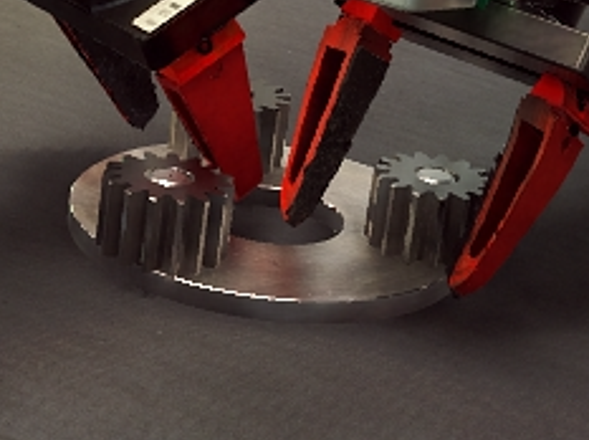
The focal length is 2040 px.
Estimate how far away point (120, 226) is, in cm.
64.7
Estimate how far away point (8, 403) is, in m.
0.566
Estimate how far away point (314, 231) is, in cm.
71.4
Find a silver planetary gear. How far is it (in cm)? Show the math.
Location: (157, 223)
Opposite edges: (98, 206), (231, 219)
Size in pixels = sqrt((231 - 98)^2 + (219 - 206)^2) = 134 px
Actual size: about 4.3 cm
Distance from the camera = focal length * actual size / size in pixels = 2040 * 4.3 / 134 = 65.5 cm
